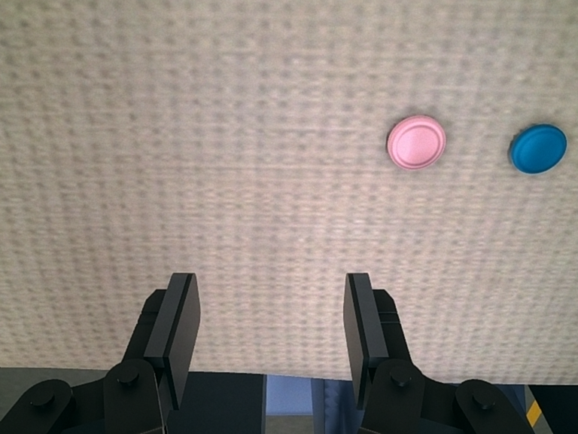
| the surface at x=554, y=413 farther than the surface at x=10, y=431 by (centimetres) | 48.3 |
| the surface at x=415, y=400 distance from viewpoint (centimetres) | 11.0 |
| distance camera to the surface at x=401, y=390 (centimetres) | 11.2 |
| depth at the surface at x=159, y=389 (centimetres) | 12.0 |
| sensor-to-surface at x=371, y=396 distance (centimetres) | 11.0 |
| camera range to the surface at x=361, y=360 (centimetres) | 12.5 |
